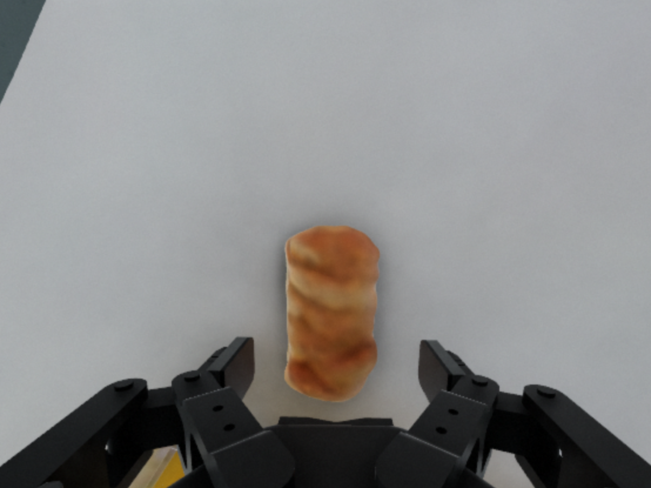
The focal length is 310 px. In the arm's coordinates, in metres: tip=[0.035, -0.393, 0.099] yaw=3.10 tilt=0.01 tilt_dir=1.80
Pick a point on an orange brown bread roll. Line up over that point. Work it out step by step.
Orange brown bread roll: at (344, 255)
Where the gripper would land: (337, 333)
Offset right in the image ≈ 0.003 m
Offset up in the image ≈ 0.045 m
Image right, in the arm's axes = (cos(yaw), sin(yaw)) = (cos(3.10), sin(3.10)) = (-0.999, 0.042)
Image up, in the arm's axes = (-sin(yaw), cos(yaw)) = (-0.042, -0.999)
Move = offset right × image right + offset up × image up = 0.003 × (-0.999, 0.042) + 0.045 × (-0.042, -0.999) = (-0.005, -0.045) m
Target = tip + move = (0.035, -0.393) + (-0.005, -0.045) = (0.030, -0.438) m
Distance to move = √((-0.005)² + (-0.045)²) = 0.045 m
Lined up already (within 0.02 m)? 0.045 ≥ 0.02, so no
